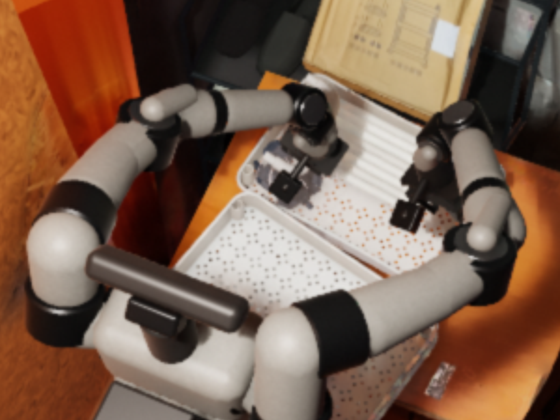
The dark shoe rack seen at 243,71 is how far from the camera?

Its depth is about 2.07m.

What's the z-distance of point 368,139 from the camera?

Maybe 1.93m.

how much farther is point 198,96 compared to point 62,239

My estimate is 0.30m.

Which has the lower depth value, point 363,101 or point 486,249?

Point 486,249.

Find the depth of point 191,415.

About 1.21m from the camera.

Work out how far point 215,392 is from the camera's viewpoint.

Somewhere near 1.20m.

